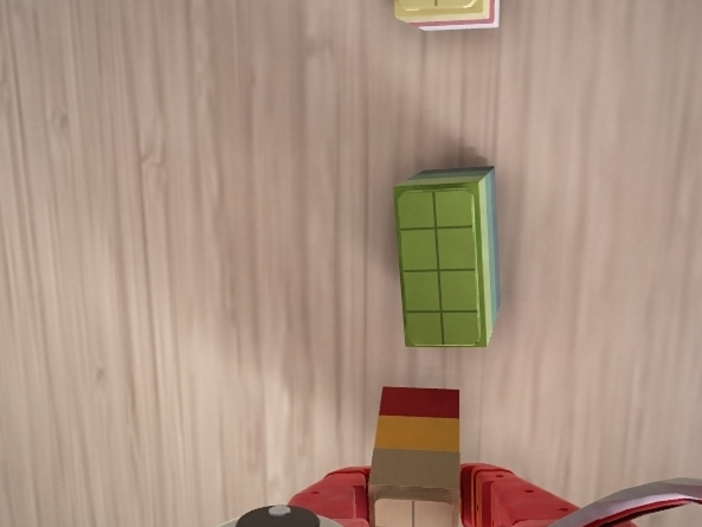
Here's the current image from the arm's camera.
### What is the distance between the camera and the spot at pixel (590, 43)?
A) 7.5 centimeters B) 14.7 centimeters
B) 14.7 centimeters

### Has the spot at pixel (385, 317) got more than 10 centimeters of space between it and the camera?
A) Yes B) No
A) Yes

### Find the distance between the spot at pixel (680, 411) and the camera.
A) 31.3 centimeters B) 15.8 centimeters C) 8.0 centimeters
B) 15.8 centimeters

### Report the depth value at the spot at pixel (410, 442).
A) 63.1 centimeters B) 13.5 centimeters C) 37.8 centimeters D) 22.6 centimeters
B) 13.5 centimeters

